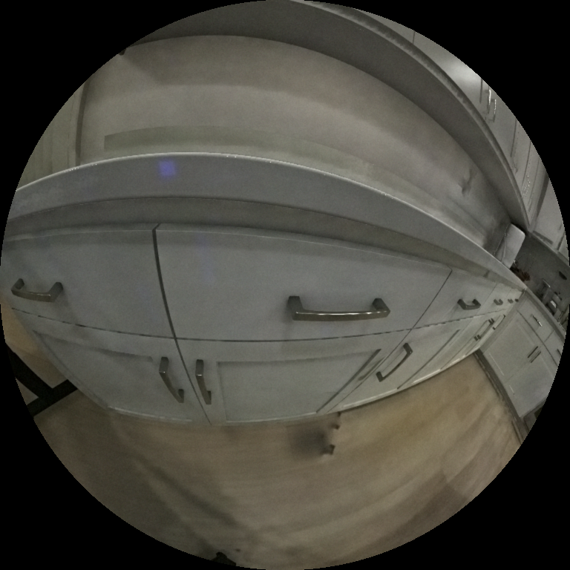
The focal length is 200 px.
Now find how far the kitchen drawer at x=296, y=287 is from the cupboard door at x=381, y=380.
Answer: The distance is about 46.0 centimetres.
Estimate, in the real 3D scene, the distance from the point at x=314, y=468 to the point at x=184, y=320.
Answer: They're about 85.9 centimetres apart.
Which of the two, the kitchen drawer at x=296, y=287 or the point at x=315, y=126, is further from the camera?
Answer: Looks like the point at x=315, y=126.
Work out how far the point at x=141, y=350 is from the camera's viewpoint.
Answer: Close to 25.7 centimetres.
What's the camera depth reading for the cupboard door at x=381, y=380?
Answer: Maybe 48.5 centimetres.
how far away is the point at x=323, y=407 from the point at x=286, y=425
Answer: My estimate is 25.1 centimetres.
